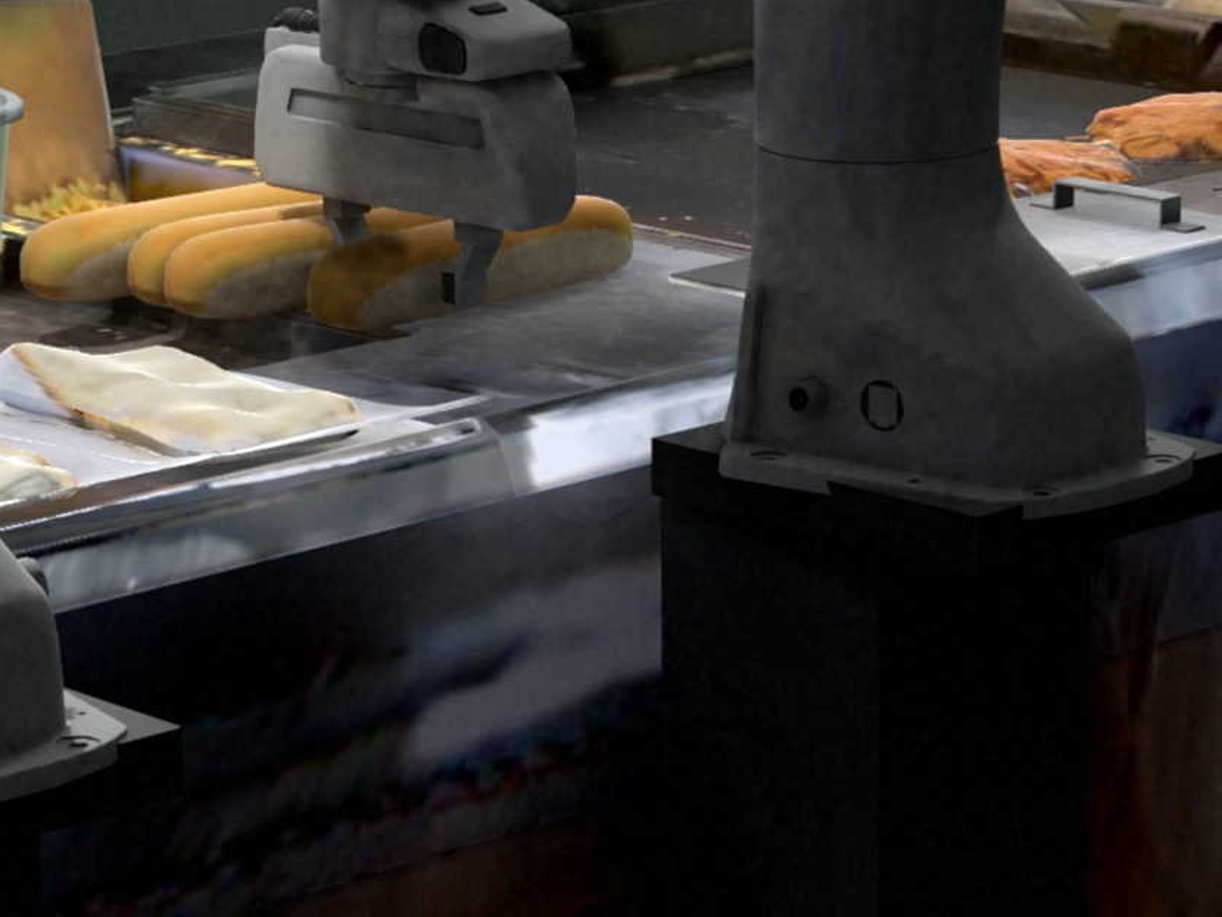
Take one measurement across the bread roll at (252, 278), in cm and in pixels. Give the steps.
Actual size ≈ 4.6 cm
Edge pixels: (245, 226), (257, 316)
Size in pixels = sqrt((257 - 245)^2 + (316 - 226)^2) = 91 px
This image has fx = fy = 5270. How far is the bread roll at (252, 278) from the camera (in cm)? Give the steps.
Depth = focal length * actual size / size in pixels = 5270 * 4.6 / 91 = 266.4 cm
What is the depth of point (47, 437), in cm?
244.9
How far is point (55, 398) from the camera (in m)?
2.468
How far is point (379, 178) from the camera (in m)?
2.650
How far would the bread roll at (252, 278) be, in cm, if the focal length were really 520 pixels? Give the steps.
Depth = focal length * actual size / size in pixels = 520 * 4.6 / 91 = 26.3 cm
